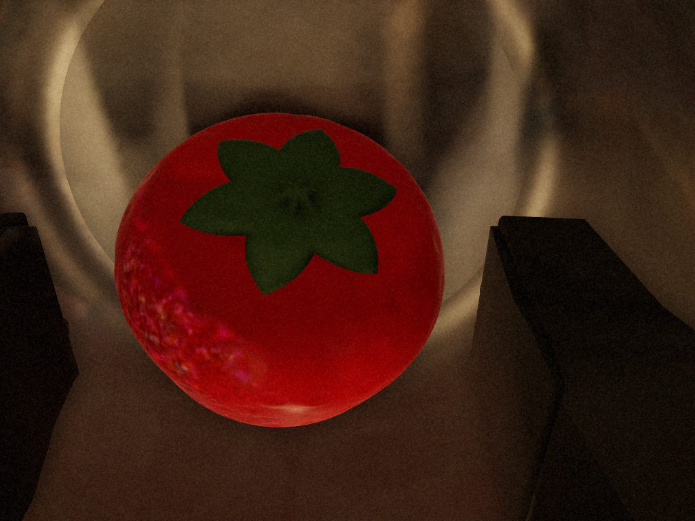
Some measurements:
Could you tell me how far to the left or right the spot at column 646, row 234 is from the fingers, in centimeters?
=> 5.0 right
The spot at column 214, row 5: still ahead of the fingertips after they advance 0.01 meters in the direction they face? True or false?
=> True.
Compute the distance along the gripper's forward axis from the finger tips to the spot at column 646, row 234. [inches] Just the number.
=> 0.4
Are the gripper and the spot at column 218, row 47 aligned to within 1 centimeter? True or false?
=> False.
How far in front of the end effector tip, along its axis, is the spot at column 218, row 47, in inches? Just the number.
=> 1.0
